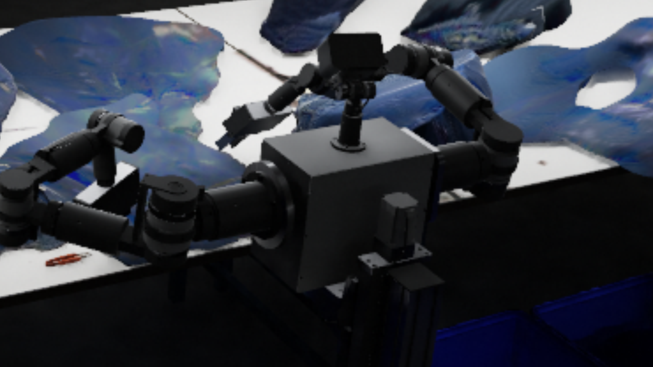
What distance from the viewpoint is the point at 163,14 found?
15.033ft

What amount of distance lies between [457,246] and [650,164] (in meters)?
1.427

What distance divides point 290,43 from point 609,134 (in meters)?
0.920

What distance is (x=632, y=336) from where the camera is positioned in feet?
13.983

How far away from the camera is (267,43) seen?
14.679 feet

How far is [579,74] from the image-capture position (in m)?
4.429

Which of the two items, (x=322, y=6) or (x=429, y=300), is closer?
(x=429, y=300)

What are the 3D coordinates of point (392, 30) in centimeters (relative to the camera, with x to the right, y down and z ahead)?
(19.3, -44.5, 467.1)

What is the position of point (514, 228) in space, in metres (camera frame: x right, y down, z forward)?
(0.642, 0.154, 5.503)

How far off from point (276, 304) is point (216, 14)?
905mm

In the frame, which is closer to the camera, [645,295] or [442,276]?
[645,295]

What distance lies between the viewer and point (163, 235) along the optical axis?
9.347ft

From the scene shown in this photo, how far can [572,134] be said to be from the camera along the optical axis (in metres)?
4.068

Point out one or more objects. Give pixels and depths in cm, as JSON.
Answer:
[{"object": "denim garment", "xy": [135, 64], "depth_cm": 410.3}]

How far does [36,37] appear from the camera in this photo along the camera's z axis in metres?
4.182

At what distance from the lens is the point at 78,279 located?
320.6 cm

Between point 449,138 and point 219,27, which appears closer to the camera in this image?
point 449,138

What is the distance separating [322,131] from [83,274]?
1.880 feet
